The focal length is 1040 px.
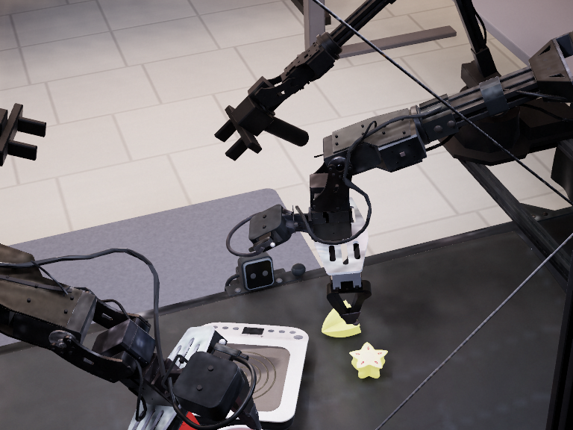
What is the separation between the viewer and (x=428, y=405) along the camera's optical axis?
1.31m

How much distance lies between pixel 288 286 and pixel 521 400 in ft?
1.24

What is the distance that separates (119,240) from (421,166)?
92.8cm

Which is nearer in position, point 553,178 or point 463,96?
point 463,96

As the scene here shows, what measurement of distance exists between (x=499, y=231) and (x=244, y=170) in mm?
1622

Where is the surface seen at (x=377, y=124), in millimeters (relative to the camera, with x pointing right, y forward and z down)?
(103, 1182, -103)

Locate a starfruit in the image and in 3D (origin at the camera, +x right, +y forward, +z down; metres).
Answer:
[370,363], at (0.107, 1.331, 0.190)

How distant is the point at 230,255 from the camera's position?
2802 mm

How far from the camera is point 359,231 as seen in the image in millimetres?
1201

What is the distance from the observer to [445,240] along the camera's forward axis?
62.36 inches

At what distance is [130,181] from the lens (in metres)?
3.12

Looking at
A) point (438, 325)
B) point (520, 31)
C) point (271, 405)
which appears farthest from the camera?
point (520, 31)

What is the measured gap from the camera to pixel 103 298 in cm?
267.6

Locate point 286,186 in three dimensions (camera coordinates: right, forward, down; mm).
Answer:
(-1, 3067, -85)

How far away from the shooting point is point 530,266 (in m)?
1.52

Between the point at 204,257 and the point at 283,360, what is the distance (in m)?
1.48

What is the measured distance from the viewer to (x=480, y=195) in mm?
2988

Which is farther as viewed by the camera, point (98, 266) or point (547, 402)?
point (98, 266)
